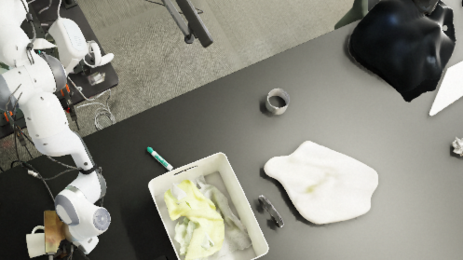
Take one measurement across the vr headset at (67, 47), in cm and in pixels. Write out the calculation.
Physical span ~ 16.0 cm
Endpoints: (48, 30), (81, 60)
Apparent span = sqrt((81 - 48)**2 + (60 - 30)**2) = 45 px
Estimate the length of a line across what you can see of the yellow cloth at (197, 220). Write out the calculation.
Physical span ~ 28.8 cm
Endpoints: (183, 179), (209, 255)
Apparent span = sqrt((209 - 183)**2 + (255 - 179)**2) = 80 px
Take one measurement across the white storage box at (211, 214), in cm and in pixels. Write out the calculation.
Physical span ~ 31.8 cm
Endpoints: (167, 235), (246, 199)
Apparent span = sqrt((246 - 167)**2 + (235 - 199)**2) = 87 px
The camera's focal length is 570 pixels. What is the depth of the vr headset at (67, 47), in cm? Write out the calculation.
Distance from the camera = focal length * physical span / apparent span = 570 * 16.0 / 45 = 202.7 cm
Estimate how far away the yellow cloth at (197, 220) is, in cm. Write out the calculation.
Distance from the camera = focal length * physical span / apparent span = 570 * 28.8 / 80 = 205.2 cm
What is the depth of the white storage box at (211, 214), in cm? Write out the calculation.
Distance from the camera = focal length * physical span / apparent span = 570 * 31.8 / 87 = 208.3 cm
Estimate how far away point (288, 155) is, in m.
2.152
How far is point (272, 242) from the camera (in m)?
2.041
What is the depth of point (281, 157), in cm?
211.0
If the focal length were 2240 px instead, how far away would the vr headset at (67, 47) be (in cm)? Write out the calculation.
Distance from the camera = focal length * physical span / apparent span = 2240 * 16.0 / 45 = 796.4 cm
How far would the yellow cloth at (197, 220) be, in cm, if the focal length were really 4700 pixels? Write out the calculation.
Distance from the camera = focal length * physical span / apparent span = 4700 * 28.8 / 80 = 1692.0 cm
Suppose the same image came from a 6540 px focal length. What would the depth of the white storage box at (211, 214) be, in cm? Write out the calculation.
Distance from the camera = focal length * physical span / apparent span = 6540 * 31.8 / 87 = 2390.5 cm
